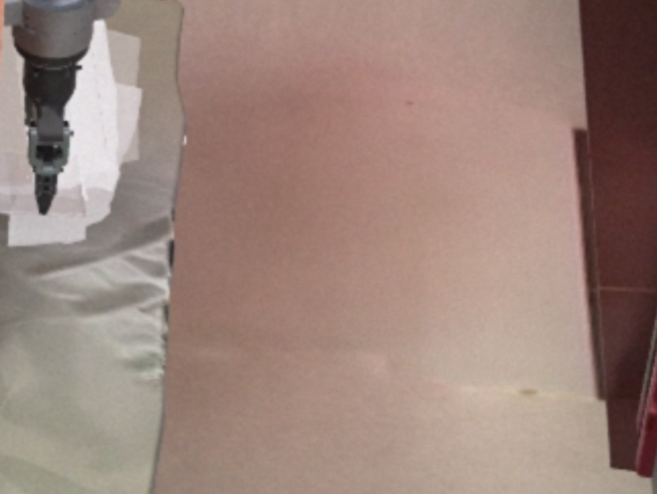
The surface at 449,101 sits 5.45 m from the camera.
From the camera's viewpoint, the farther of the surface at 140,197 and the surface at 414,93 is the surface at 414,93.
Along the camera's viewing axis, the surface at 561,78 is 5.50 m out.
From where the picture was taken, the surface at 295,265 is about 5.20 m away.
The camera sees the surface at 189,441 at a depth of 4.97 m.
